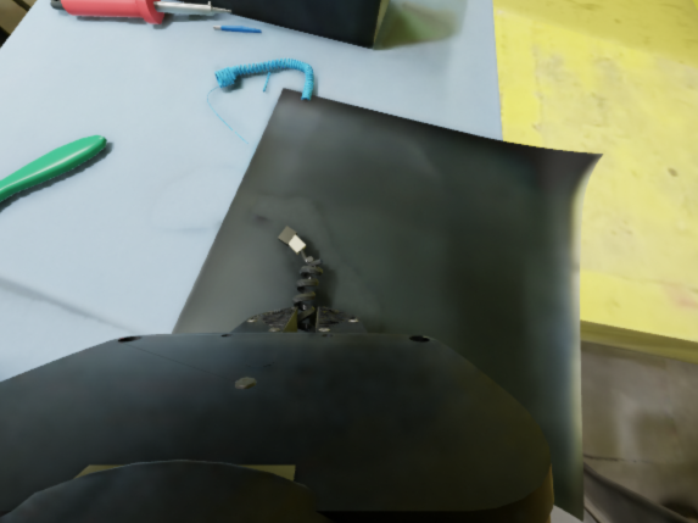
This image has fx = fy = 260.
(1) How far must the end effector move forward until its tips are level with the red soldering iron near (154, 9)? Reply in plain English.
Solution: About 7.8 centimetres along the axis.
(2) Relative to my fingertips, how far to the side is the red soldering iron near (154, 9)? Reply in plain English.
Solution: Just about 19.1 centimetres to the left.
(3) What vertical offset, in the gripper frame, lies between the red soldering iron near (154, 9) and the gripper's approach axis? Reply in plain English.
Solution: 33.5 centimetres up relative to the gripper axis.
